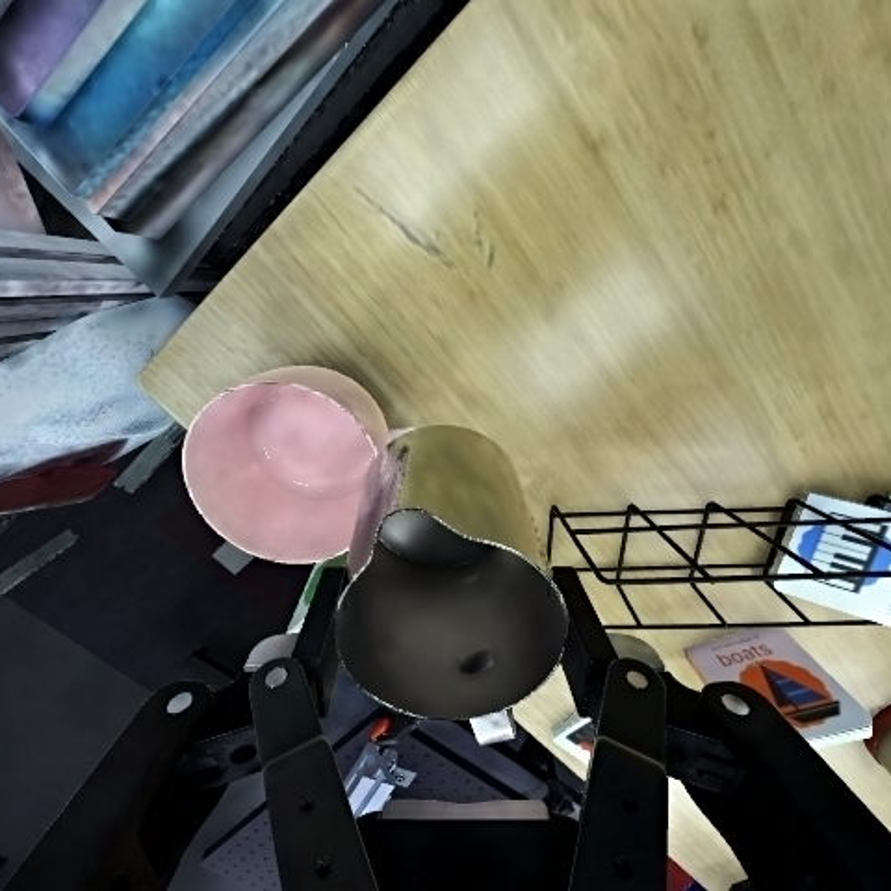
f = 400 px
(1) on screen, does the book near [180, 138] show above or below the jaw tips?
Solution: above
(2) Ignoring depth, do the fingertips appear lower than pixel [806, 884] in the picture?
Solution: no
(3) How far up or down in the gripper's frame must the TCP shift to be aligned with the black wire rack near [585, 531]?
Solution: down: 7.1 cm
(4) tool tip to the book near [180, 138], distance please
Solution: 30.0 cm
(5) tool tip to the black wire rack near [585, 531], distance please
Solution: 19.3 cm
